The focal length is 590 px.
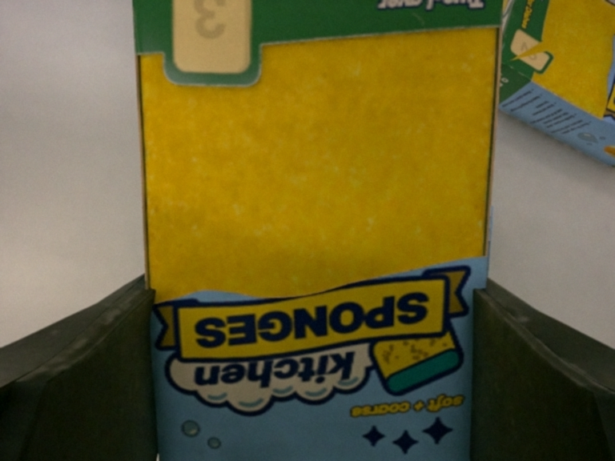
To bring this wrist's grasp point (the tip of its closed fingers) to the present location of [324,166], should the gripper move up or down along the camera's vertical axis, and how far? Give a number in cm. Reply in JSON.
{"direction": "up", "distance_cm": 1.8}

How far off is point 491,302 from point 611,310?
0.983 ft

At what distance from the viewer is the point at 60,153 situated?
29.7 centimetres

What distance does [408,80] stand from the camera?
11.2 cm

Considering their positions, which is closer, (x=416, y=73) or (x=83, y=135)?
(x=416, y=73)

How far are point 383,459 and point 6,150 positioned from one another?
0.250 meters

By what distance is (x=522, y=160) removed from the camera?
36.4cm

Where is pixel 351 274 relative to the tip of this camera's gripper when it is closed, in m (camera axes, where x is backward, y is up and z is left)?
(0.022, -0.004, -0.007)

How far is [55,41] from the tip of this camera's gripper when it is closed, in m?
0.233

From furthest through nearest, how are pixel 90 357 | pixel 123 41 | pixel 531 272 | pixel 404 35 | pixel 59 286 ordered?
pixel 531 272 → pixel 123 41 → pixel 59 286 → pixel 404 35 → pixel 90 357

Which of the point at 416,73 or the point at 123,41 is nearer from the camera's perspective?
the point at 416,73

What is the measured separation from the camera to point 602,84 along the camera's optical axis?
1.076 feet

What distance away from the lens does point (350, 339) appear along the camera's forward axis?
0.121 metres

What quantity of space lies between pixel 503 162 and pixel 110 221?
23.1cm

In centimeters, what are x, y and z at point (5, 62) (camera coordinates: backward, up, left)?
(-29.7, 8.5, 15.2)

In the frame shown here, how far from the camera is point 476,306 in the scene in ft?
0.388

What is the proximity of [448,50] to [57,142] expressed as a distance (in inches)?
9.50

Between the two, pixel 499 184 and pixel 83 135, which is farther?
pixel 499 184

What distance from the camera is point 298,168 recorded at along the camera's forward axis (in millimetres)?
114

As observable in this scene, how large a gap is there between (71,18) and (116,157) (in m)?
0.077

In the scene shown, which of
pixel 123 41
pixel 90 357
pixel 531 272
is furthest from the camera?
pixel 531 272

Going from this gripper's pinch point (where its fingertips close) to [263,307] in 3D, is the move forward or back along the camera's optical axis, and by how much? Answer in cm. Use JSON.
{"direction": "back", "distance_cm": 2.1}

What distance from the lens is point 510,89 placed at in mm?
336

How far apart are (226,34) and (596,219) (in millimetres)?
329

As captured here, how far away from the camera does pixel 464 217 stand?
0.383ft

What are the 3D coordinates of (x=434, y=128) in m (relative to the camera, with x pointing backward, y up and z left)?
(-0.113, 0.020, -0.024)

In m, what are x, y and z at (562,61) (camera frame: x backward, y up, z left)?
(-0.323, 0.093, -0.140)
